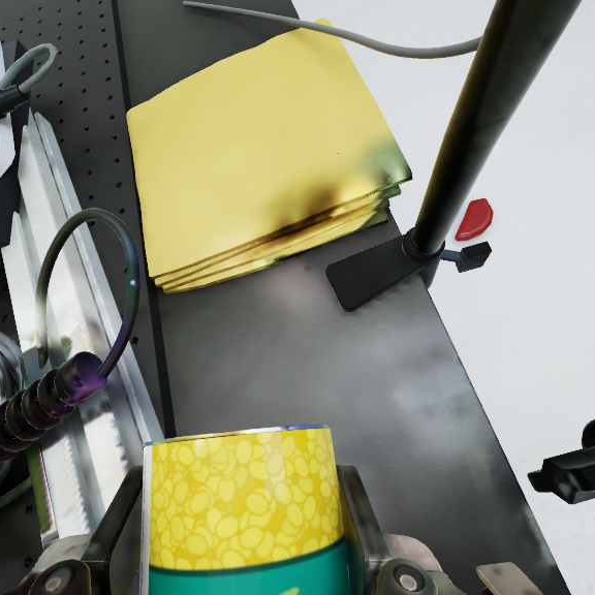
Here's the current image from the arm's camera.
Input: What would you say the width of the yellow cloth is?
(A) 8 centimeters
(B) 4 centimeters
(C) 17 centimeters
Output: C
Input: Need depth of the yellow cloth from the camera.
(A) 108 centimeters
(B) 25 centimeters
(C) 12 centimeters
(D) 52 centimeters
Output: B
